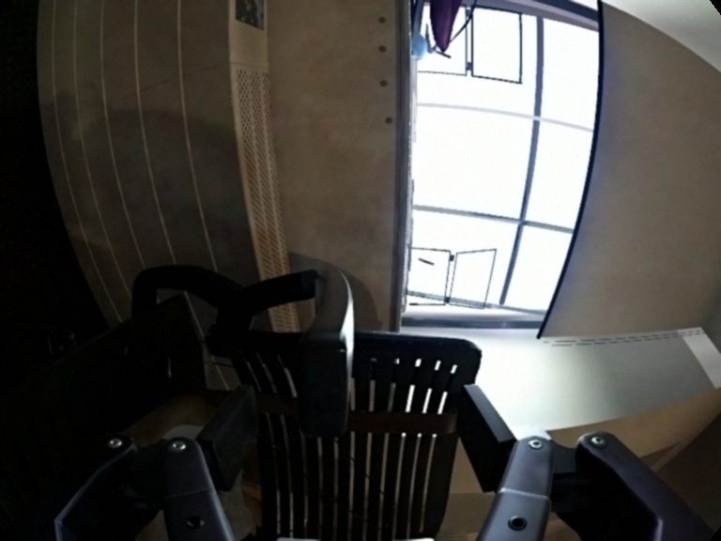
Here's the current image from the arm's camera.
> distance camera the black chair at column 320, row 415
0.108 m.
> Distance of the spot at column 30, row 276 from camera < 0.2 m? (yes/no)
No.
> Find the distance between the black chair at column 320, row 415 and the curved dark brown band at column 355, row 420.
0.283 m.
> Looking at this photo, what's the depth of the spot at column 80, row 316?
0.491 m.
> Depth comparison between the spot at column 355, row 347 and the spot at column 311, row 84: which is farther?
The spot at column 311, row 84.
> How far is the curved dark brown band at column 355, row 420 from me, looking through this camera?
0.357 m.
